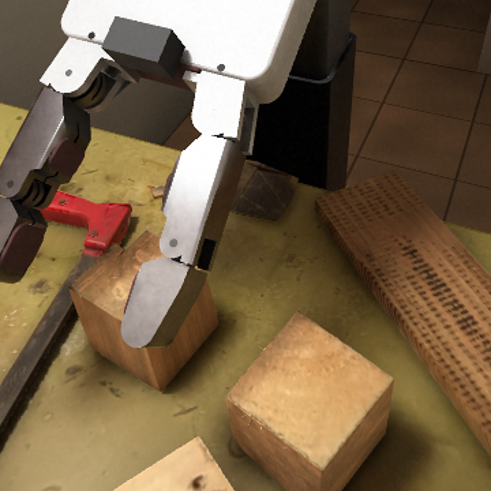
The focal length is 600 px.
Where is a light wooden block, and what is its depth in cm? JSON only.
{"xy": [338, 416], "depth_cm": 36.3}
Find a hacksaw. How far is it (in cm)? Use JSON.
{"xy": [109, 227], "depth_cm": 56.1}
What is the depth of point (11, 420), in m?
0.45
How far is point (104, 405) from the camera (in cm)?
45.7
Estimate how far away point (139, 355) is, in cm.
44.1
